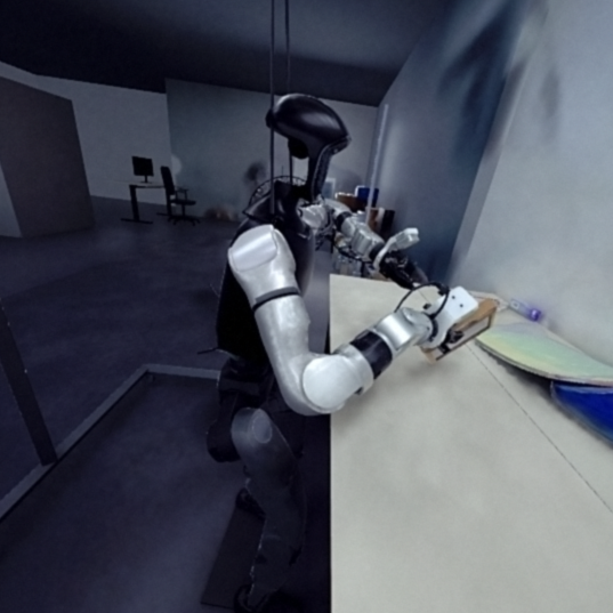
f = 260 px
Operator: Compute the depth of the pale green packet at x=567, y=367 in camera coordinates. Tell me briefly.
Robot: It's about 0.570 metres away.
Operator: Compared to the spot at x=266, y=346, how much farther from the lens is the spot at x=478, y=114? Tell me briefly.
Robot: I'd say 1.138 metres.
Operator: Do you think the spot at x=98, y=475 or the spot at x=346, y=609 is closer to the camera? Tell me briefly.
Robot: The spot at x=346, y=609, I think.
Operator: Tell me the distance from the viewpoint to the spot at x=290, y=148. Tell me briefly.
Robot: Roughly 0.428 metres.
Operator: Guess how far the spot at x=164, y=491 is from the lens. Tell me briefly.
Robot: Estimated at 1.101 metres.
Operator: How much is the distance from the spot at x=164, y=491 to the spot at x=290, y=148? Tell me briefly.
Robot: It's about 1.271 metres.
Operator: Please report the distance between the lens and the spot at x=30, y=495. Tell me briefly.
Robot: Close to 1.074 metres.
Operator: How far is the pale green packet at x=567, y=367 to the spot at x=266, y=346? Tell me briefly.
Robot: That's roughly 0.711 metres.
